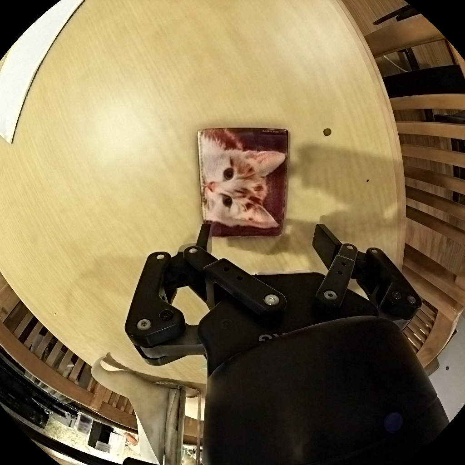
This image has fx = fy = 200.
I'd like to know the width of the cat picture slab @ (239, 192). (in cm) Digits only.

7.5

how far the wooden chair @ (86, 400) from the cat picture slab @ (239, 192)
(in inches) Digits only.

29.5

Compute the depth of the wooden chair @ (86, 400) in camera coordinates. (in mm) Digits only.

343

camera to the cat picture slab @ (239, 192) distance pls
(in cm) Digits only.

16.8

